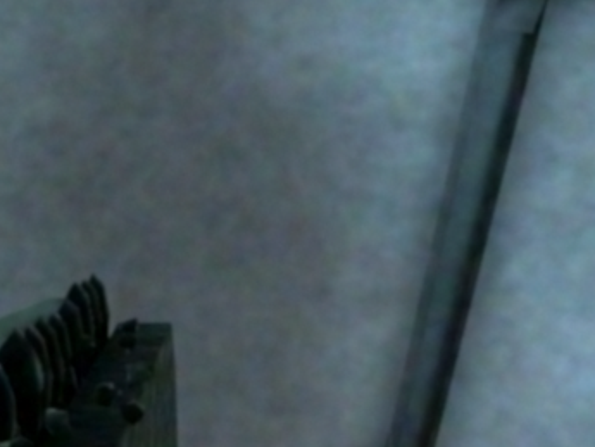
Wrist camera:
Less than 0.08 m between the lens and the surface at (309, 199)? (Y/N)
N.
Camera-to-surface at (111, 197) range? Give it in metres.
About 0.199 m.
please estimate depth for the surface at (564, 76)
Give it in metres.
About 0.186 m.
